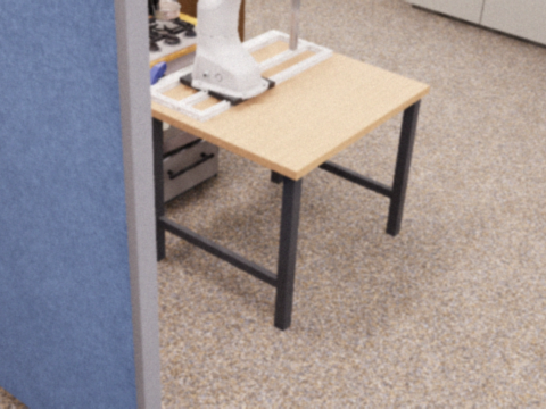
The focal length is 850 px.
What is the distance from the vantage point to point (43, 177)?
1552 millimetres

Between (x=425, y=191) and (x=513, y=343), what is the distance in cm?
78.8

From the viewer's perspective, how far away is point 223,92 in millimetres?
2287

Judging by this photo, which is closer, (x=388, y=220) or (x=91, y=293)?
(x=91, y=293)

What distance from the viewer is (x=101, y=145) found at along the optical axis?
139.8cm

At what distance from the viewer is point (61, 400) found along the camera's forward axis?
1.893m

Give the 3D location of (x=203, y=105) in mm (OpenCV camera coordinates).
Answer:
(-188, -268, 2290)

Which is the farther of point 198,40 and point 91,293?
point 198,40

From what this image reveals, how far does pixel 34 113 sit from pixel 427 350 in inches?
50.75

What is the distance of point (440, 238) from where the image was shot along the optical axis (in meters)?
2.743

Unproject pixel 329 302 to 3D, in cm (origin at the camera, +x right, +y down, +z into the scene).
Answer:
(16.3, 28.4, 244.5)

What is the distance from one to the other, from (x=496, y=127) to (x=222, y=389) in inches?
71.35

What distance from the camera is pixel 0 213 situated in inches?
67.36

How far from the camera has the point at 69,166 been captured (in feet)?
4.864

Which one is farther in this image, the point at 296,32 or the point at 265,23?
the point at 265,23

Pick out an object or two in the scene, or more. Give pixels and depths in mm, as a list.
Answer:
- silver metal pot (166, 7): 2689 mm

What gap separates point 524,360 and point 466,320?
0.667 ft

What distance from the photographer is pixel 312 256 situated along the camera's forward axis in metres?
2.629
